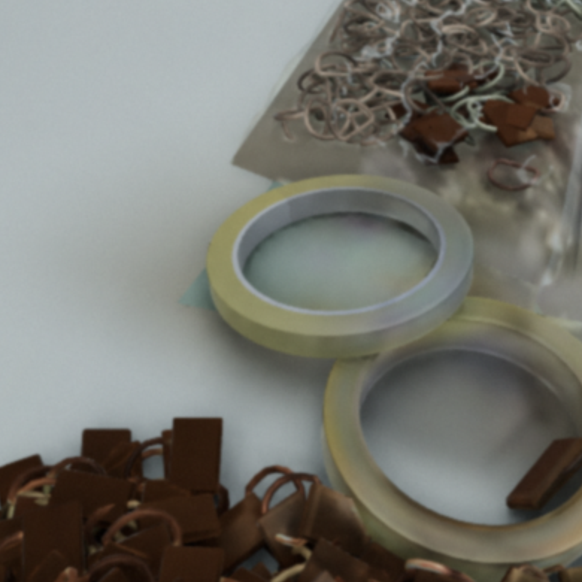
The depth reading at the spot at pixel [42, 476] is 262 millimeters.
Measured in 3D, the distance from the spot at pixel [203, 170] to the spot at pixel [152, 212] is 33 millimeters.
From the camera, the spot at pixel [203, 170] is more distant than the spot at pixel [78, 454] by 93 millimeters.
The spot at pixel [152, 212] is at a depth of 349 millimeters.
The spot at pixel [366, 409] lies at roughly 284 millimeters from the camera.
